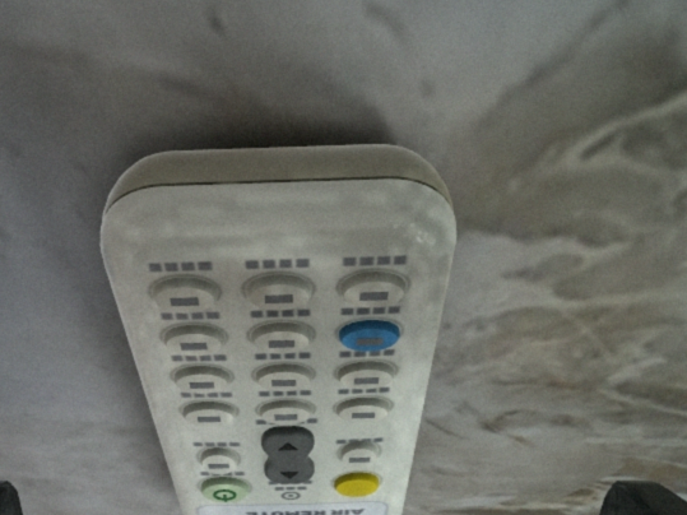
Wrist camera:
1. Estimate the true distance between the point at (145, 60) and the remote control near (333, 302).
~0.041 m
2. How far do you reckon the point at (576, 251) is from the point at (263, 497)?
~0.075 m
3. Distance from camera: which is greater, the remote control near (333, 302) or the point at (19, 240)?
The point at (19, 240)
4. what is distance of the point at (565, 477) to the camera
~0.221 m
